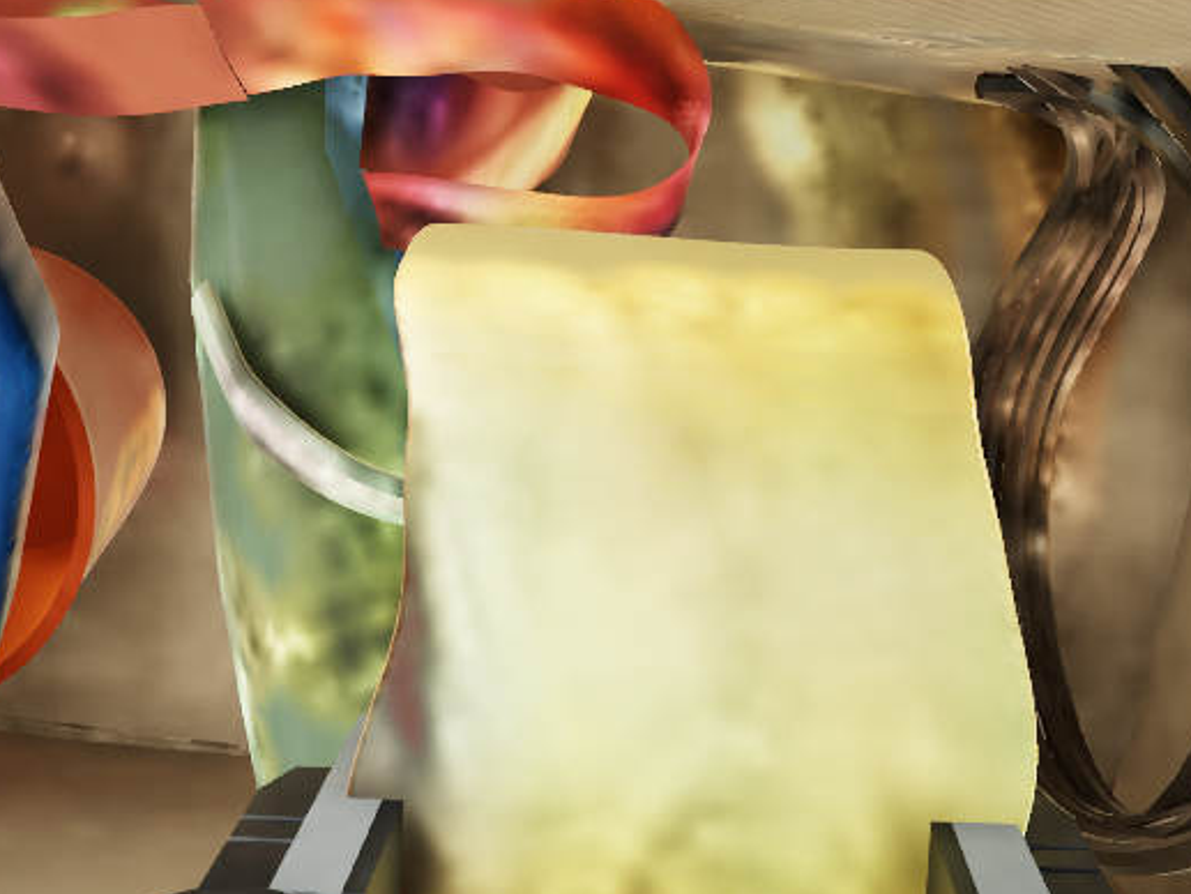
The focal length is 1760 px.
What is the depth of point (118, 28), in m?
0.186
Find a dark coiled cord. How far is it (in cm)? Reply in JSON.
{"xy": [1148, 118], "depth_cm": 21.6}
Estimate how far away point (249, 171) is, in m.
0.203
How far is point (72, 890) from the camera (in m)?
0.238
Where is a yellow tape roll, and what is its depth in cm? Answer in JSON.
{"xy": [724, 738], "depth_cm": 13.4}
